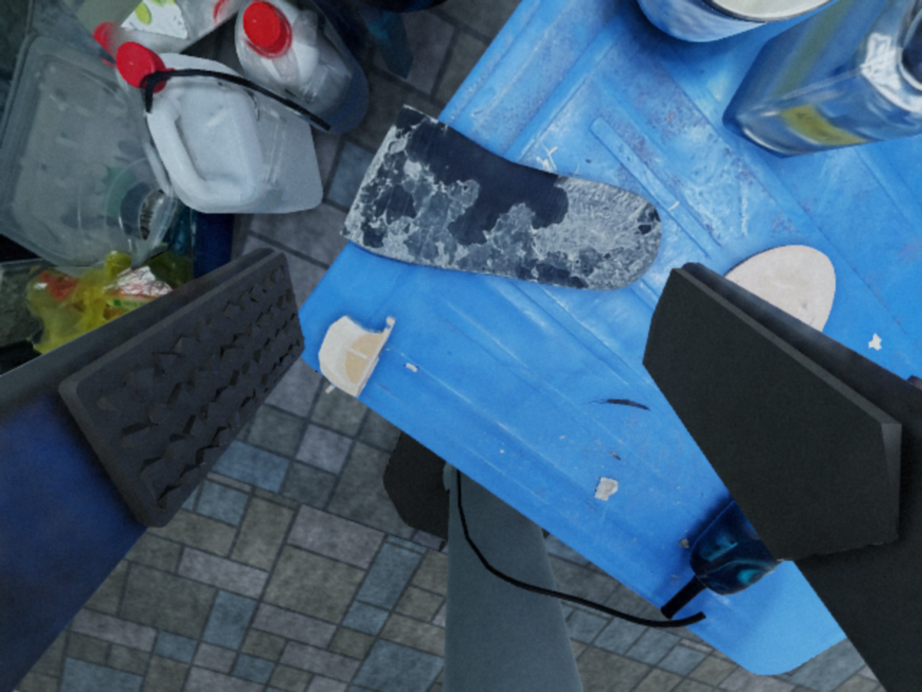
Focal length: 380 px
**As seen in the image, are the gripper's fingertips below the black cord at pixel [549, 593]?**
no

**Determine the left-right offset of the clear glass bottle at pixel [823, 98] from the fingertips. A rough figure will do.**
6 in to the right

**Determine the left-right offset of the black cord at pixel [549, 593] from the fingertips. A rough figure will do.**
3 in to the right

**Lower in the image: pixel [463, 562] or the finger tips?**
pixel [463, 562]

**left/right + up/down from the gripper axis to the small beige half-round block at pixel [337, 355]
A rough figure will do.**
4 in to the left, 4 in down

